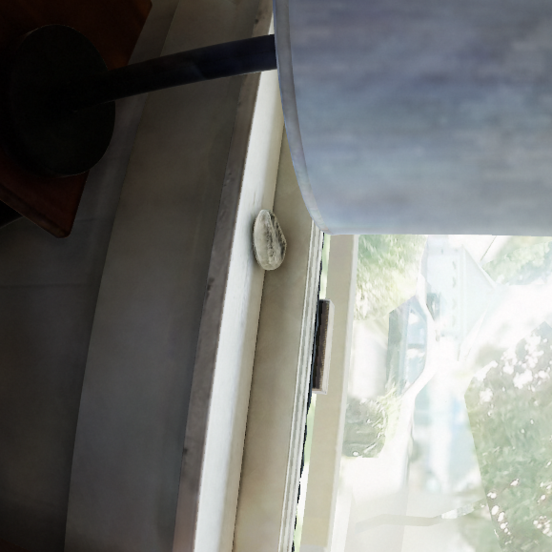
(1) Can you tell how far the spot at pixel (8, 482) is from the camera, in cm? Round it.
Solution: 48 cm
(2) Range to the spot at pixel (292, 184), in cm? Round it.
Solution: 54 cm
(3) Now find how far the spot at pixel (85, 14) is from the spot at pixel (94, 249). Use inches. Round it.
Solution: 11 in
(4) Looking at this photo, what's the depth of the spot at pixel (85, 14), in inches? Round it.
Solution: 19 in
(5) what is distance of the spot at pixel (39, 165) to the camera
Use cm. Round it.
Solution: 40 cm
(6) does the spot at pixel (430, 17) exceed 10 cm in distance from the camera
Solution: Yes
